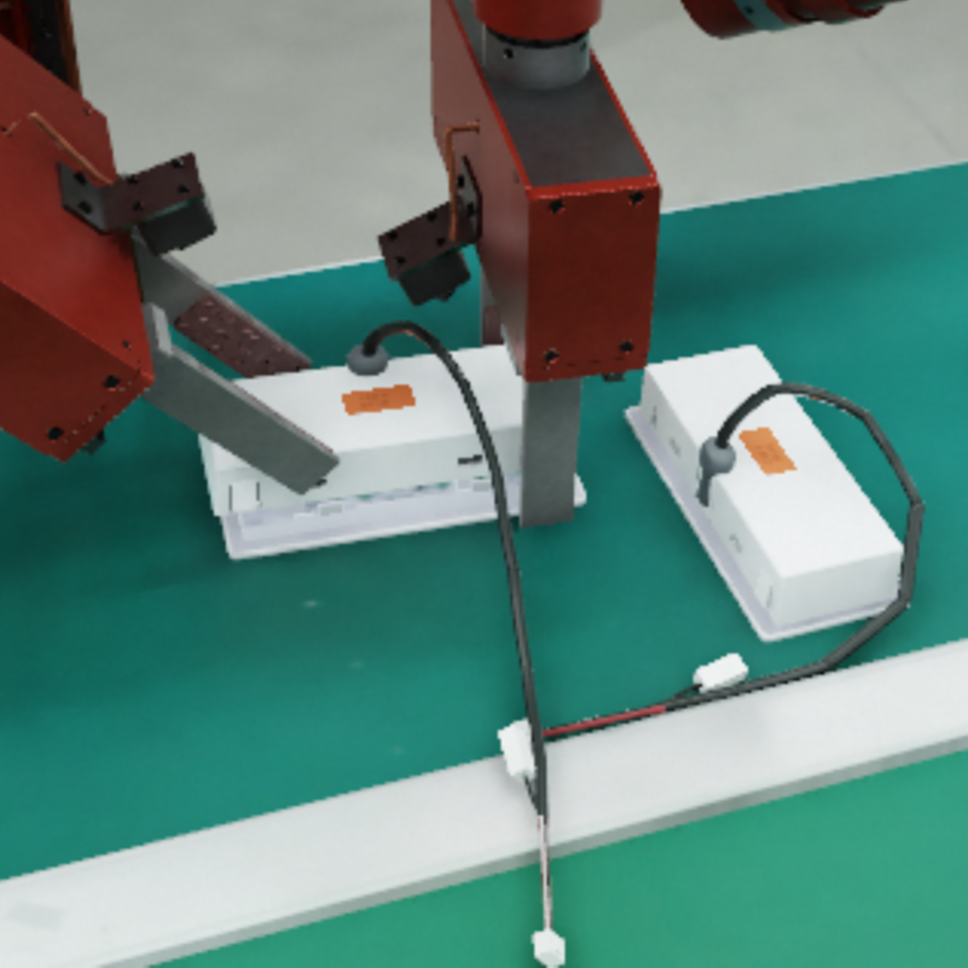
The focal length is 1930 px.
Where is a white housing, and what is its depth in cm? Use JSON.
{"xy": [752, 496], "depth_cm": 72.2}
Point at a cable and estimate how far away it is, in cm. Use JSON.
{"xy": [517, 746], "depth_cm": 63.8}
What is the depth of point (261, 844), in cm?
61.8
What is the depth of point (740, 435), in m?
0.749
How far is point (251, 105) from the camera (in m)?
2.473
